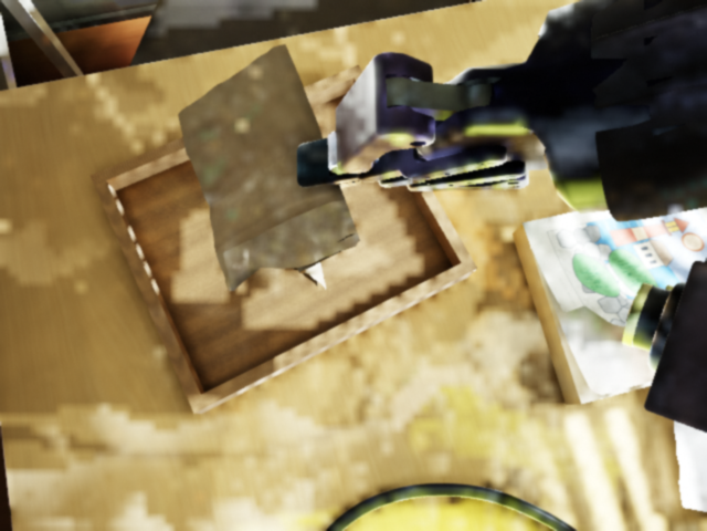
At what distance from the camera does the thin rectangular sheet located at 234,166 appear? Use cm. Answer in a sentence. The depth is 29.6 centimetres.
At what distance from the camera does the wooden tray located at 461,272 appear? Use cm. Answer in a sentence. The depth is 36.1 centimetres.
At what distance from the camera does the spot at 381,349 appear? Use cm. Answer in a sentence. The depth is 36.9 centimetres.
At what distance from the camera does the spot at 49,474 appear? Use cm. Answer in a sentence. The depth is 33.5 centimetres.
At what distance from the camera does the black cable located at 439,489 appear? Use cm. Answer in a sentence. The depth is 34.1 centimetres.
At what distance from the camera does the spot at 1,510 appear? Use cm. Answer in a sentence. The depth is 98.7 centimetres.
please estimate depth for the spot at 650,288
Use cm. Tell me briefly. 15.4 centimetres or so.
